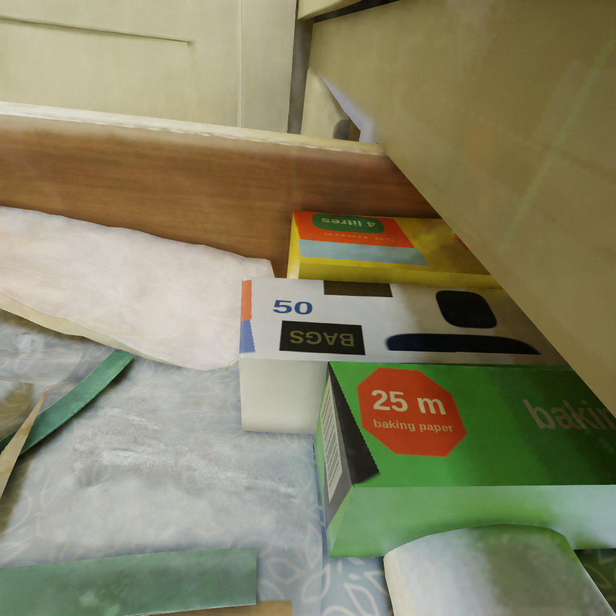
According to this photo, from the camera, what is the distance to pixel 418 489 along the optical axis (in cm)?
9.1

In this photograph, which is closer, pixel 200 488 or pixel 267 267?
pixel 200 488

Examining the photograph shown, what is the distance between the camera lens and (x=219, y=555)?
10.4 cm

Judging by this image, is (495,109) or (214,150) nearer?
(495,109)

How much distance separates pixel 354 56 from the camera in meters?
0.276

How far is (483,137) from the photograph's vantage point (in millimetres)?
99

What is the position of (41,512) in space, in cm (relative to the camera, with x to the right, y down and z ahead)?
(-8.5, 6.5, 11.3)

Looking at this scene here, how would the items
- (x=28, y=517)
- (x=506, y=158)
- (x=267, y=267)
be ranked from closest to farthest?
1. (x=506, y=158)
2. (x=28, y=517)
3. (x=267, y=267)

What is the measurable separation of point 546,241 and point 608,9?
4.1 cm

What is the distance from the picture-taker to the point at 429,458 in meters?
0.097

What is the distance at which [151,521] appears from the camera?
11.3 centimetres

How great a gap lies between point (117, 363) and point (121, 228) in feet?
0.284

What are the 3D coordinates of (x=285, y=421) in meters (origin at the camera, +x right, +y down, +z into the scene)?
(-0.009, 0.046, 0.144)

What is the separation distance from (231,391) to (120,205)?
123 millimetres

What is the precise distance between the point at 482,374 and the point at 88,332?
164mm

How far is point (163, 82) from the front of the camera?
2.587 feet

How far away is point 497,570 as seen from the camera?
0.310 feet

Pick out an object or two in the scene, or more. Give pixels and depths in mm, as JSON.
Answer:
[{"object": "cream panel", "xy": [337, 126], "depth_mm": 238}]
